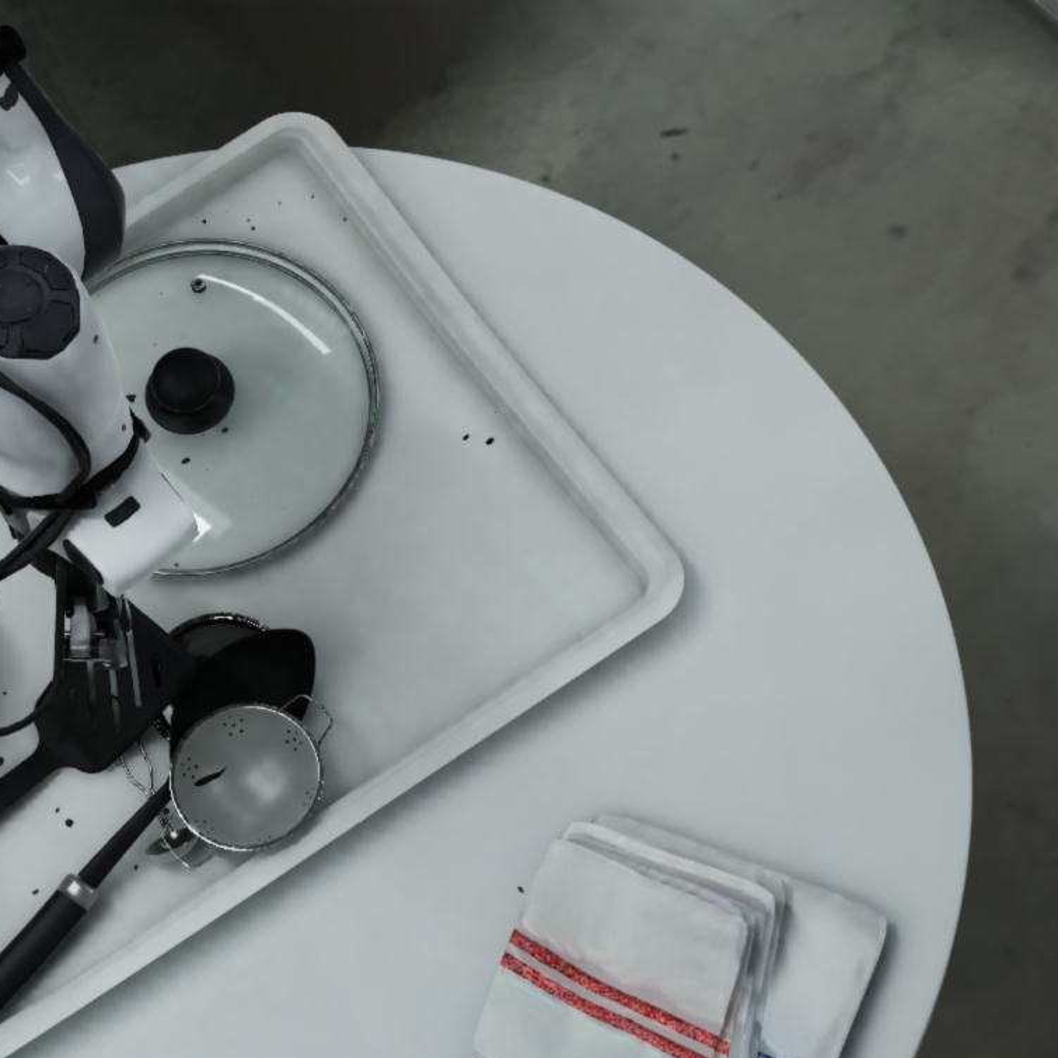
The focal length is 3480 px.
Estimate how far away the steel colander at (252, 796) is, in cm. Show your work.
Actual size ≈ 9.7 cm
Opposite edges: (226, 706), (267, 847)
Apparent size = sqrt((267 - 226)^2 + (847 - 706)^2) = 147 px
Distance from the camera = focal length * actual size / apparent size = 3480 * 9.7 / 147 = 229.6 cm
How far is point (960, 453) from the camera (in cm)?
305.3
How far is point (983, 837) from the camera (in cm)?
291.7
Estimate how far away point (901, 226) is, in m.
3.14
